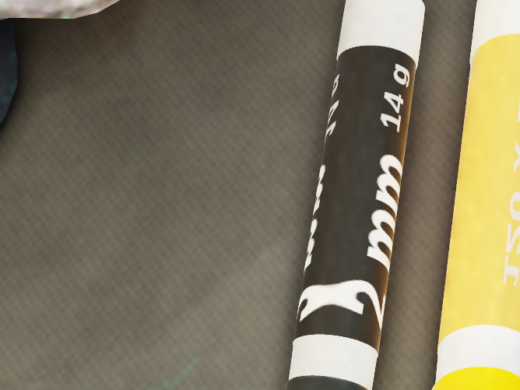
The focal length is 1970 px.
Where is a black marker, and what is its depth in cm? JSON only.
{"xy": [332, 376], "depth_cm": 35.9}
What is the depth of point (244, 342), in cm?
38.1
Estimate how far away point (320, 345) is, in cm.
36.4
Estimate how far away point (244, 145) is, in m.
0.406
